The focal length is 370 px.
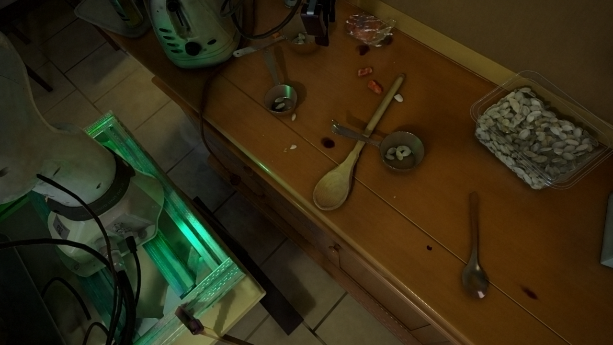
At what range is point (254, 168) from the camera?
37.86 inches

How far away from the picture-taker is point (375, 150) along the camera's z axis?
64.1 cm

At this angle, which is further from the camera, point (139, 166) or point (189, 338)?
point (139, 166)

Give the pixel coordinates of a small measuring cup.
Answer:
(278,89)

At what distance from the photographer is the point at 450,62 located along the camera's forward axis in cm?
70.6

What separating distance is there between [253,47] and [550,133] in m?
0.532

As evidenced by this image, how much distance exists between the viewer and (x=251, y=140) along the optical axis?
67.5 cm

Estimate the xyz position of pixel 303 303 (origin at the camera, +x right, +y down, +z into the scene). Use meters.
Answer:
(-0.012, 0.486, 1.378)

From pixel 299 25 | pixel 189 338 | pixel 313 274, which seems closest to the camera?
pixel 189 338

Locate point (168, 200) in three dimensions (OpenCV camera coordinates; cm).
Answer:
(-28.2, 5.6, 76.0)

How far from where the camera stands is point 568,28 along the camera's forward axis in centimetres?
52.2

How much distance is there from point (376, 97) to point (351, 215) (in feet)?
0.769

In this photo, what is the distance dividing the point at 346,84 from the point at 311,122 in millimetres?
108

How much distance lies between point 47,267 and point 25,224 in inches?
4.87

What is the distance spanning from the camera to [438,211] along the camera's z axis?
1.914 ft

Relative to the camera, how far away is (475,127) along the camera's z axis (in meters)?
0.641

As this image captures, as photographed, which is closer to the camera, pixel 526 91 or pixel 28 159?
pixel 28 159

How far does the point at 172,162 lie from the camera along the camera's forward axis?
1.703m
